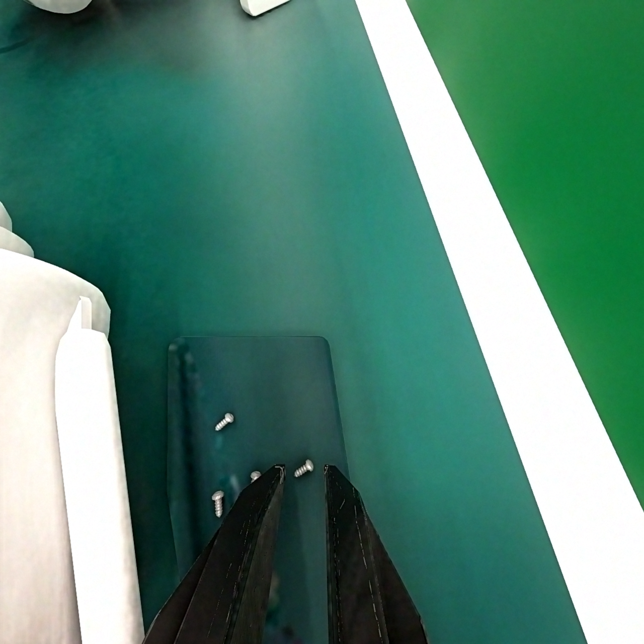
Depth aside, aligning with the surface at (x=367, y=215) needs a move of 31 mm to the right and 100 mm up.
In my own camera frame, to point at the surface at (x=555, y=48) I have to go up.
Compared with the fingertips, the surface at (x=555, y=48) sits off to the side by 176 mm to the right.
